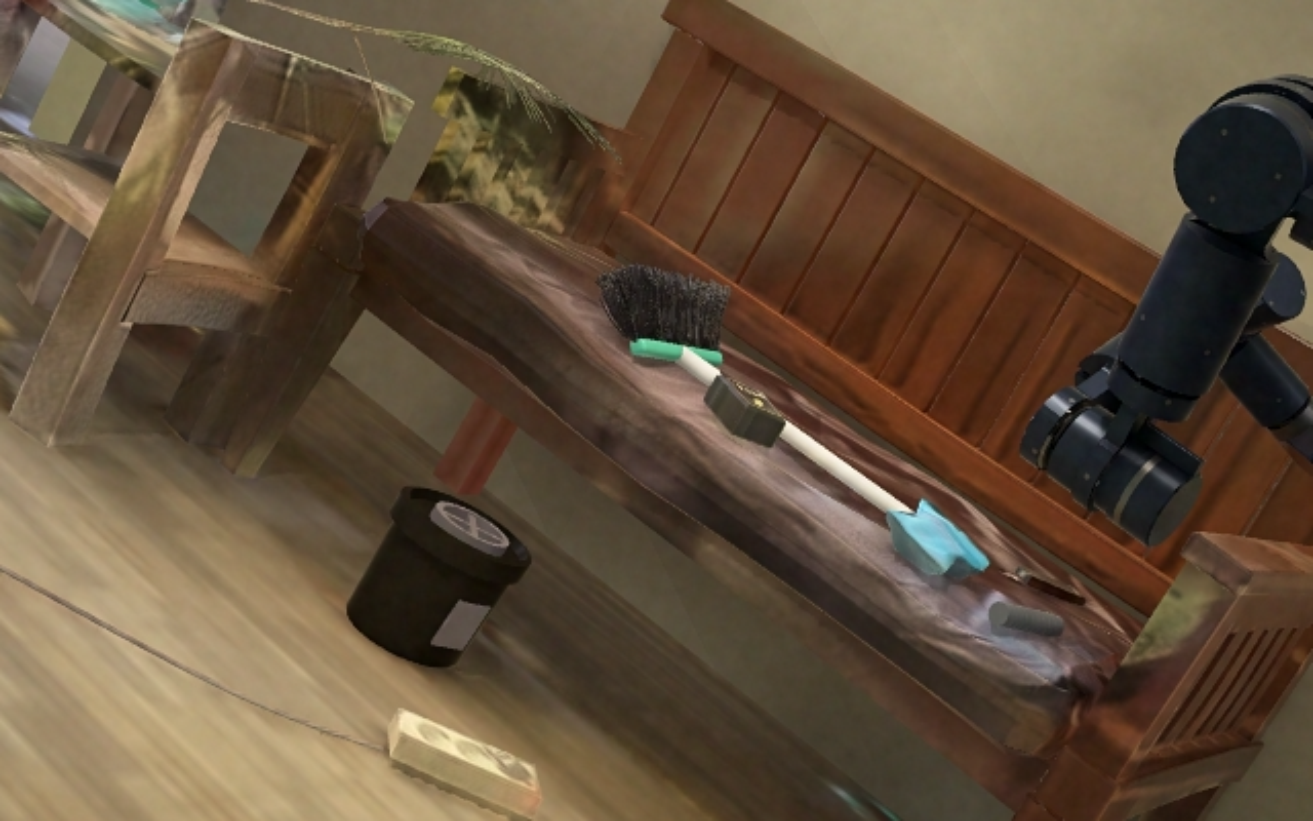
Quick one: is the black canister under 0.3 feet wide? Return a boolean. False
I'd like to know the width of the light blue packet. 0.3 feet
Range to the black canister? 7.5 feet
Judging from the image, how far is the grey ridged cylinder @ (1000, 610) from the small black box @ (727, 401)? 1.3 feet
